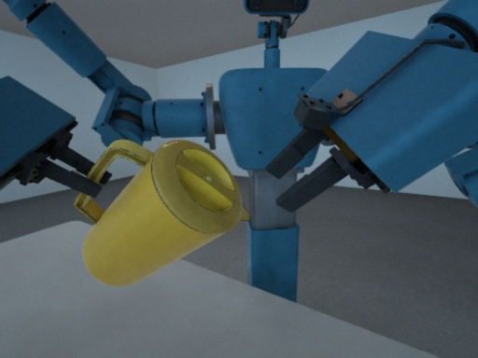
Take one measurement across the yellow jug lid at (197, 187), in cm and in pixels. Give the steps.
Physical span ≈ 14.0 cm
Endpoints: (158, 148), (236, 225)
Span in the image = √((236 - 158)² + (225 - 148)²) = 110 px
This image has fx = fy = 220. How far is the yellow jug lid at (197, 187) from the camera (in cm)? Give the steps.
Depth = focal length · physical span / span in the image = 220 · 14.0 / 110 = 28.0 cm
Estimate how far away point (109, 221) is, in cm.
31.6
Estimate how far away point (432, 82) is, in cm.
14.0
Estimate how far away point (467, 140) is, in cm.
14.1
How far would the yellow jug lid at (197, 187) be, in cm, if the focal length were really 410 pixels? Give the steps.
Depth = focal length · physical span / span in the image = 410 · 14.0 / 110 = 52.2 cm
